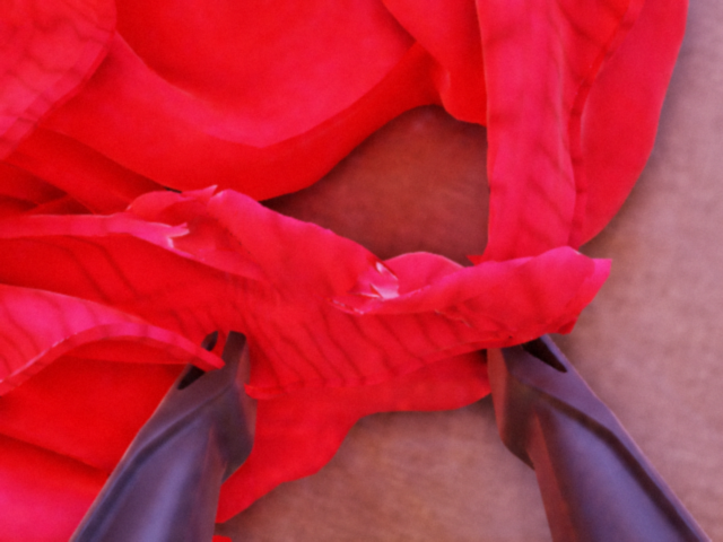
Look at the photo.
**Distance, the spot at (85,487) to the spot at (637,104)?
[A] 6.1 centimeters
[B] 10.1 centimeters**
B

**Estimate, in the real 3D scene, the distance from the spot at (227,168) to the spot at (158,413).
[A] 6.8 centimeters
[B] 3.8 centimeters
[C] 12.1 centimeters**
B

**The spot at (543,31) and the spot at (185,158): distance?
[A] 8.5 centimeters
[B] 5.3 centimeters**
B

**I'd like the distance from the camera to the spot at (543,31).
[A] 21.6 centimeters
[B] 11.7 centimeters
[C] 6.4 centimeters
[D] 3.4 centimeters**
C

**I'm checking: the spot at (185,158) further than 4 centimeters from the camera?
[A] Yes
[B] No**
A

